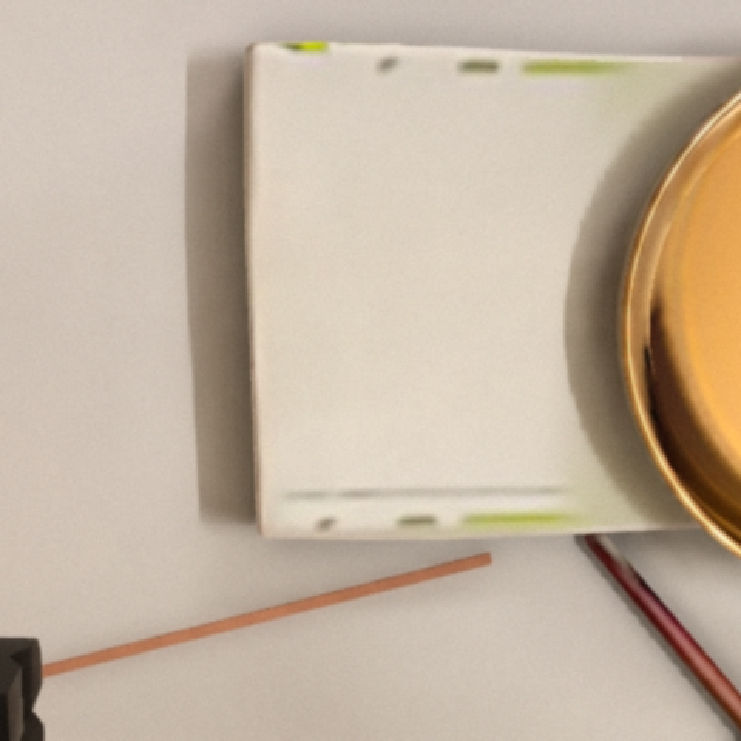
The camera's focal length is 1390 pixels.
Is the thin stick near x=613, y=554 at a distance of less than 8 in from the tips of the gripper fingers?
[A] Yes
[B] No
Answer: B
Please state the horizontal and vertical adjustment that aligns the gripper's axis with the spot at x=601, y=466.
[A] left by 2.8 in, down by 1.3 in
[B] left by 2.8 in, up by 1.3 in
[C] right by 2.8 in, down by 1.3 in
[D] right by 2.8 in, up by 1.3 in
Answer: C
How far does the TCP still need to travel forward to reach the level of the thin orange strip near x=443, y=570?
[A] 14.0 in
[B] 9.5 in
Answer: B
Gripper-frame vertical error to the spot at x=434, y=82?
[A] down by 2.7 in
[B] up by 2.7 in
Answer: B
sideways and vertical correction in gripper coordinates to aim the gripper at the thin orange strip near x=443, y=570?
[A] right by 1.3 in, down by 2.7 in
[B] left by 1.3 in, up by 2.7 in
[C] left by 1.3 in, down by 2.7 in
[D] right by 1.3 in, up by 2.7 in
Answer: A
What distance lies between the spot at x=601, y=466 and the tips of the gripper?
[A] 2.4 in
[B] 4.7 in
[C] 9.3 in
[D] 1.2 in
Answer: C
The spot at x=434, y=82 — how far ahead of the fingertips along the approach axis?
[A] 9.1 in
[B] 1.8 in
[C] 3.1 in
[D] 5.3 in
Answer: A
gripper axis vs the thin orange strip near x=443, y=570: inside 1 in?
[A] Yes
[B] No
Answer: B
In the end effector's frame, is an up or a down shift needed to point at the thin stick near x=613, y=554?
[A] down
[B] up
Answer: A
